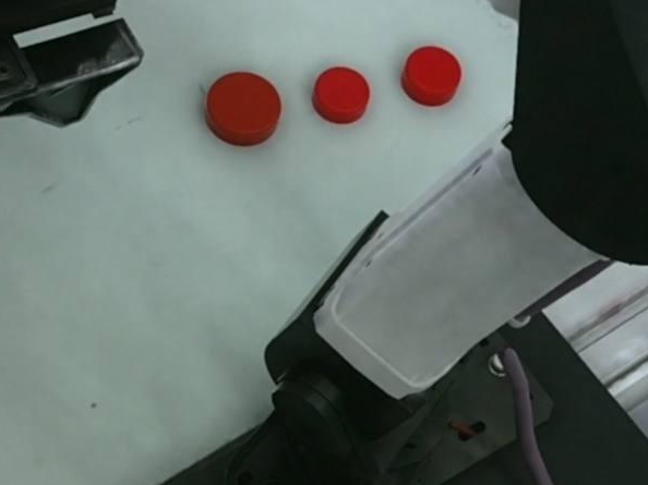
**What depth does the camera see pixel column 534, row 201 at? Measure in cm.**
It's about 64.2 centimeters away.

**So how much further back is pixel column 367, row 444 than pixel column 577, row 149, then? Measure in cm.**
by 25.2 centimeters

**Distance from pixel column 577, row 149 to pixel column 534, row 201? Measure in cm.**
Straight line: 3.8 centimeters.

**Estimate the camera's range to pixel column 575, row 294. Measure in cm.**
105.0 centimeters, roughly.

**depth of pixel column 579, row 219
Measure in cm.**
I'd say 63.4 centimeters.

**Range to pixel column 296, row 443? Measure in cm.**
That's 94.2 centimeters.

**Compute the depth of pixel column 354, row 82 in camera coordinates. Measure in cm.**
107.7 centimeters.

